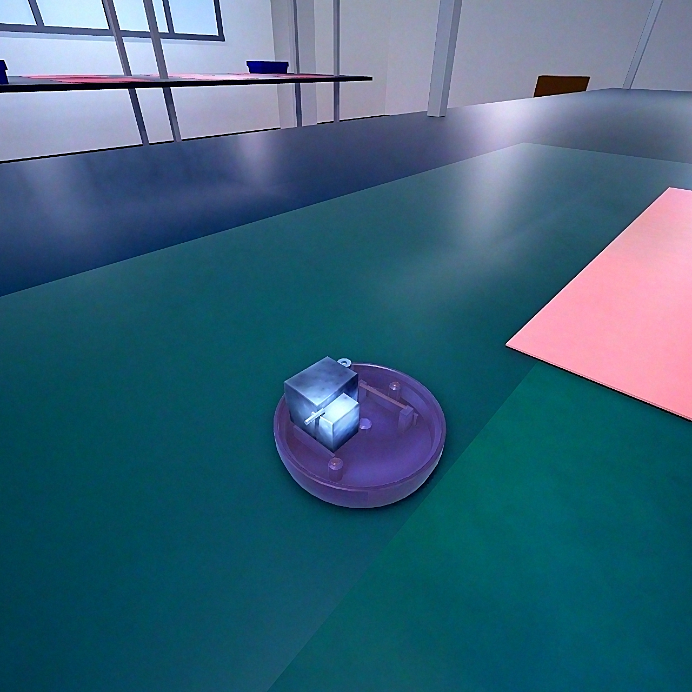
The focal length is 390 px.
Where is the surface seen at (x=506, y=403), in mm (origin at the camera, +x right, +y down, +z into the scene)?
(73, 26, 177)

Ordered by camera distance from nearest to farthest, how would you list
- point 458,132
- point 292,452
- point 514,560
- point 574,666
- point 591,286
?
point 574,666, point 514,560, point 292,452, point 591,286, point 458,132

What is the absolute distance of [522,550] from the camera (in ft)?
0.407

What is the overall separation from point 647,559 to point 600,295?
0.596ft

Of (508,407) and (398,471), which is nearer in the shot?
(398,471)

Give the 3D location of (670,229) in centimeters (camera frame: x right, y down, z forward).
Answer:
(30.0, -10.8, 36.1)

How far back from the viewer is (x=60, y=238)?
0.330 metres

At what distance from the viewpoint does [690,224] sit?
0.373 m

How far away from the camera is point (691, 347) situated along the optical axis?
210 mm

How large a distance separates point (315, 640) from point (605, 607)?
0.270ft

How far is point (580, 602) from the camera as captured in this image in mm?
112

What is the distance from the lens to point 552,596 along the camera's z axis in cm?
11.4

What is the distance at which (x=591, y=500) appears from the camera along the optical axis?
138 millimetres

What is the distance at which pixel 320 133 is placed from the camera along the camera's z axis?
81.2 centimetres

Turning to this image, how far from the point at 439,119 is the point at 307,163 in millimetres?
639

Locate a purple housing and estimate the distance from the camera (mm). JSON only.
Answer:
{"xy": [333, 430], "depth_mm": 138}

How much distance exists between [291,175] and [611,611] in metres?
0.525

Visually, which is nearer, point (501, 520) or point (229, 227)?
point (501, 520)
